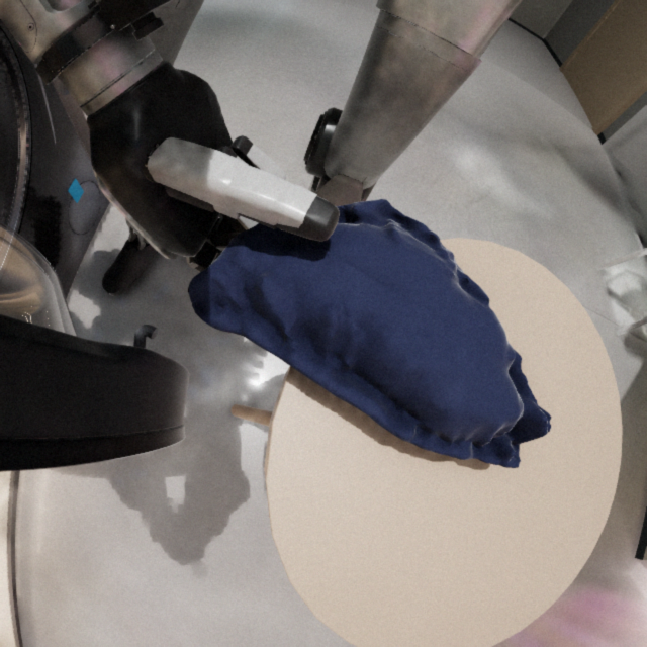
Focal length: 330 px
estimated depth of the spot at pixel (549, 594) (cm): 16.9
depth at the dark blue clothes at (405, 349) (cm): 14.1
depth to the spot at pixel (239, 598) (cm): 49.2
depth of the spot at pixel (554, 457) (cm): 20.3
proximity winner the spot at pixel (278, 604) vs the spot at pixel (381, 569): spot at pixel (381, 569)
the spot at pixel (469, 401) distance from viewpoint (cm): 13.8
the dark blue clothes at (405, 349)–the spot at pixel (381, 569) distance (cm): 13.9
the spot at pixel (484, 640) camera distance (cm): 15.2
